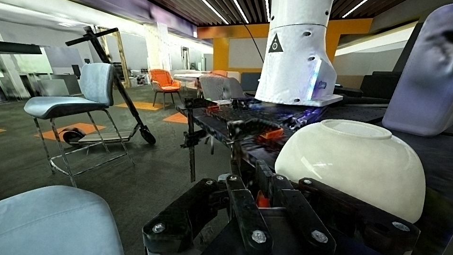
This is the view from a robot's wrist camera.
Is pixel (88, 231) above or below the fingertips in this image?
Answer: Pixel (88, 231) appears below the fingertips in the image.
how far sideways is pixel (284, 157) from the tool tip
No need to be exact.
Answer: From here, 4 centimeters to the right.
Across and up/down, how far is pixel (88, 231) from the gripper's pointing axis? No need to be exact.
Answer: Move 27 centimeters to the left and 17 centimeters down.
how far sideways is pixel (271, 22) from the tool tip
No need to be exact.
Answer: From here, 8 centimeters to the right.
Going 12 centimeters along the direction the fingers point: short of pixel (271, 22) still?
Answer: Yes
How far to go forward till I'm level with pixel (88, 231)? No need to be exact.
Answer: Around 9 centimeters forward.
